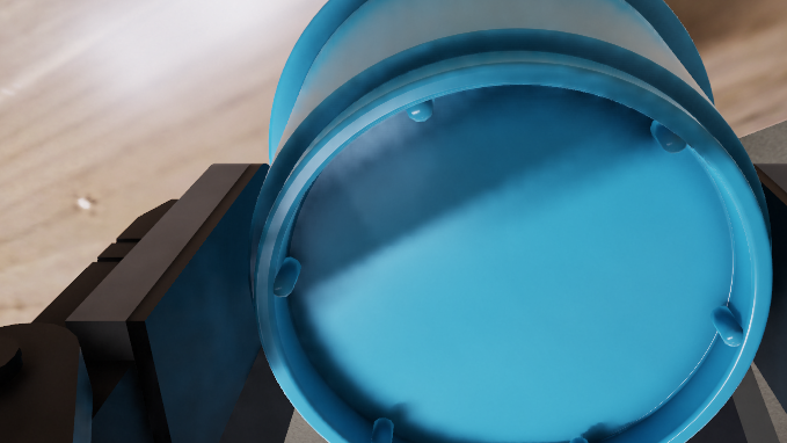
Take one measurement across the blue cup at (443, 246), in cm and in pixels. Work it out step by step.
Physical span ≈ 5.4 cm
Edge pixels: (259, 337), (719, 112)
Apparent span = √((719 − 259)² + (337 − 112)²) = 512 px
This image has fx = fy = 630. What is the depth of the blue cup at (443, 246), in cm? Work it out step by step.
Distance = focal length × physical span / apparent span = 630 × 5.4 / 512 = 6.6 cm
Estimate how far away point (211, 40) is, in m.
0.168
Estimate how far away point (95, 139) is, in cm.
18.9
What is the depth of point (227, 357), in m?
0.071
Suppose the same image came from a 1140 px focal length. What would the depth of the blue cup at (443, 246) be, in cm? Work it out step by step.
Distance = focal length × physical span / apparent span = 1140 × 5.4 / 512 = 12.0 cm
